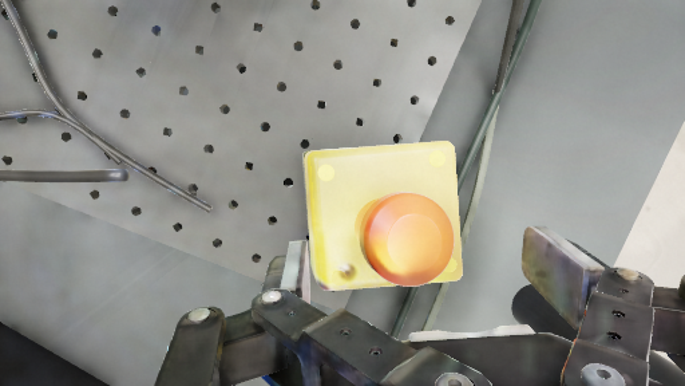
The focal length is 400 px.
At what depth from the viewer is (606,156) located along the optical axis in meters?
0.26

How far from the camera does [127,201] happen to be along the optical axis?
0.24 m

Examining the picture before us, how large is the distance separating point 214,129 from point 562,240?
0.617 feet

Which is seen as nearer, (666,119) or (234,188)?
(234,188)

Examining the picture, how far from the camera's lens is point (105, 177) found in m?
0.16

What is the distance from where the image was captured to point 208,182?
238mm

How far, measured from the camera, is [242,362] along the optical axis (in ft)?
0.34

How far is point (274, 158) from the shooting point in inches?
9.42

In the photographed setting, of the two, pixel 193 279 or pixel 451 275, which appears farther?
pixel 193 279

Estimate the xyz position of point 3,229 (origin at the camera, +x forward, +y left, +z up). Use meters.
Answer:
(0.242, 0.207, -0.022)

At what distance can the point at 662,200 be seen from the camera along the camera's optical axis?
46.41 inches

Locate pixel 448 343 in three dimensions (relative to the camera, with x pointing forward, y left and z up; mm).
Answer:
(92, -25, -35)

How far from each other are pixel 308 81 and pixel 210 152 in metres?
0.07

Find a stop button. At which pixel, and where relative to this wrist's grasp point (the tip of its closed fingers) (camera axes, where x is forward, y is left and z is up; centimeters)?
(400, 195), offset (-0.9, 0.5, 2.0)

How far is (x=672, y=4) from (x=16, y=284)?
17.73 inches

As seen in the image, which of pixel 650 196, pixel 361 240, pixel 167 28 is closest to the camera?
pixel 361 240

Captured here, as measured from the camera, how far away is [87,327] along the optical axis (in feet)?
0.83

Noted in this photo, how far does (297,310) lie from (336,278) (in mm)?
92

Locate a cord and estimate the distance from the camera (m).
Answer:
(52,115), 0.220 m
